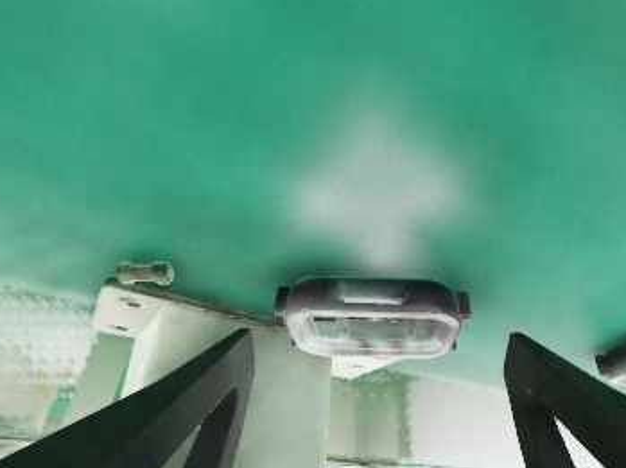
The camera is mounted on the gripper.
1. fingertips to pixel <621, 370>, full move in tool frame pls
right by 84 mm, down by 28 mm, forward by 21 mm
